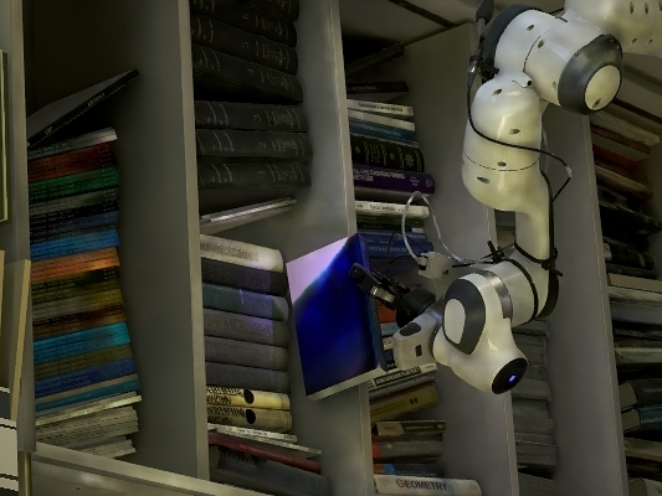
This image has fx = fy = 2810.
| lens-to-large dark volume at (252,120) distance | 4.42 m |
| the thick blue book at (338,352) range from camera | 4.33 m |
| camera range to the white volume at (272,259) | 4.48 m |
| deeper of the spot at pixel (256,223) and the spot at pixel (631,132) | the spot at pixel (631,132) |
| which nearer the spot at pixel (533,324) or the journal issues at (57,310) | the journal issues at (57,310) |
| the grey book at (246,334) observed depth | 4.38 m |
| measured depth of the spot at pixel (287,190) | 4.48 m |
